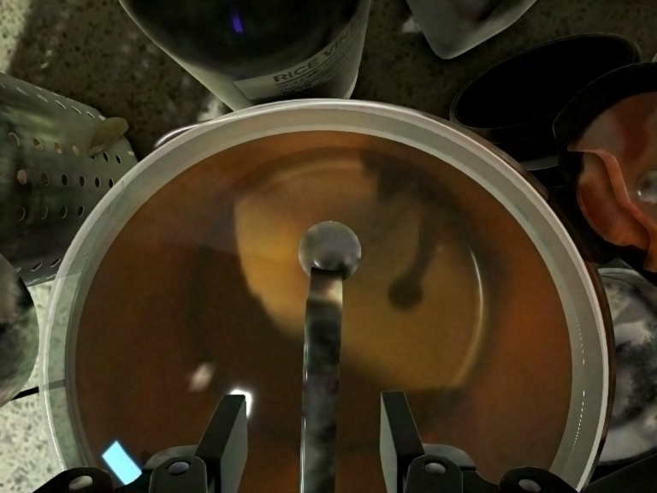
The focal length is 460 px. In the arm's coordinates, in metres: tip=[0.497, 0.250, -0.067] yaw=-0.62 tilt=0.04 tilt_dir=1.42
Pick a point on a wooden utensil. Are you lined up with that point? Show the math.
Wooden utensil: pixel (107, 126)
Going straight down, the gripper lands at: (316, 404)
Offset right in the image ≈ -0.130 m
Offset up in the image ≈ 0.115 m
Image right, in the arm's axes = (cos(yaw), sin(yaw)) = (cos(-0.62), sin(-0.62)) = (0.814, -0.581)
Image up, in the arm's axes = (-sin(yaw), cos(yaw)) = (0.581, 0.814)
Move = offset right · image right + offset up · image up = -0.130 · (0.814, -0.581) + 0.115 · (0.581, 0.814) = (-0.039, 0.169) m
Target = tip + move = (0.497, 0.250) + (-0.039, 0.169) = (0.458, 0.419) m
Length of the move = √((-0.039)² + 0.169²) = 0.173 m
Lined up (within 0.02 m)? 0.173 ≥ 0.02, so no
